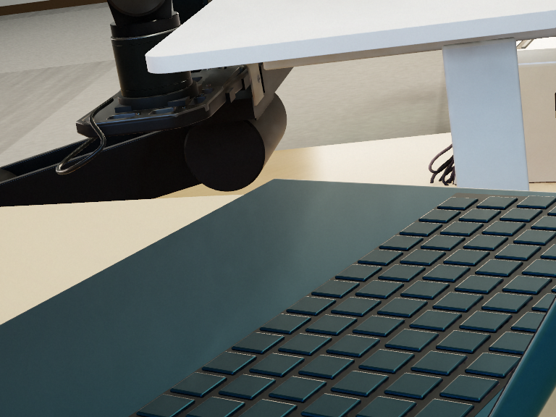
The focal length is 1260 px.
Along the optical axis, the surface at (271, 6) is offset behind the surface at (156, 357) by 0.868 meters.
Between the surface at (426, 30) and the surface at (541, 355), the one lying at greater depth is the surface at (426, 30).
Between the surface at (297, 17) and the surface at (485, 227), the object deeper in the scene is the surface at (297, 17).
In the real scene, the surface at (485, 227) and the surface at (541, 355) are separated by 0.366 meters, point to point.
